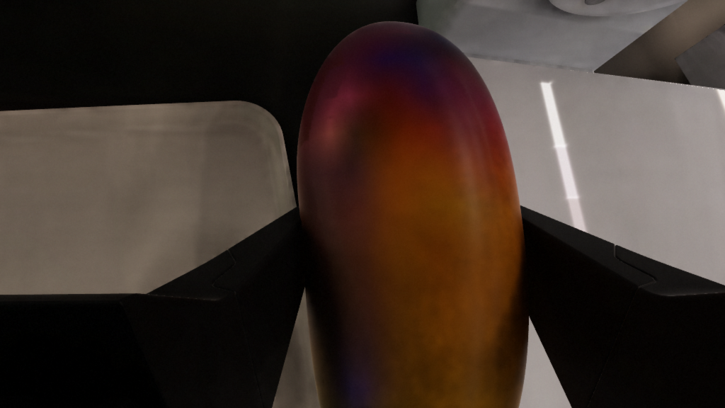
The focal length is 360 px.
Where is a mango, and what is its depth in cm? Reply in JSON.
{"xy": [385, 236], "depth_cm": 8.0}
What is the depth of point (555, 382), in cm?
17.1
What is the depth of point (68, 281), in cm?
21.4
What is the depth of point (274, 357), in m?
0.080
